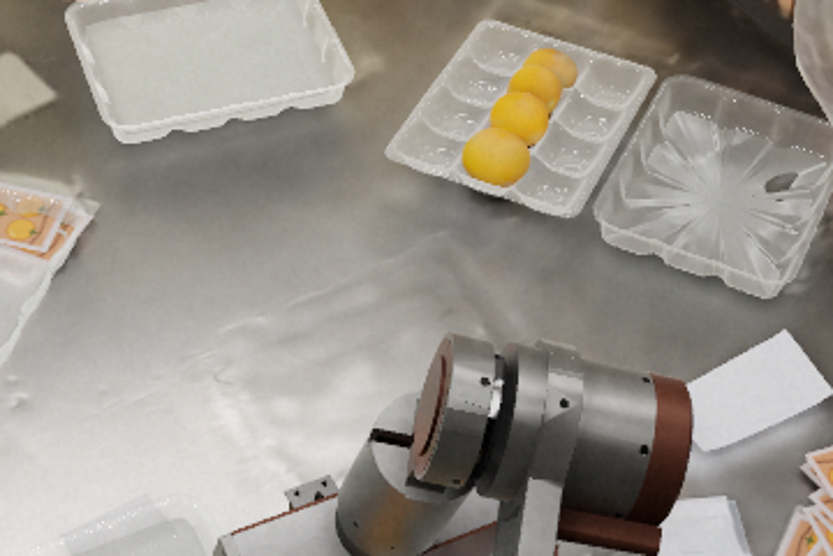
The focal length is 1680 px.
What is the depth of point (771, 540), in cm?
113.8
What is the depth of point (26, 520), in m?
1.097
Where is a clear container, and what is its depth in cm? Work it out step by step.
Location: (697, 161)
Opposite edges: (624, 149), (821, 218)
Size in pixels = √((821 − 624)² + (218 − 149)²) = 209 px
True size ≈ 16.7 cm
Distance = focal length × true size / size in pixels = 1680 × 16.7 / 209 = 134.2 cm
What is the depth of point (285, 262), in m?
1.284
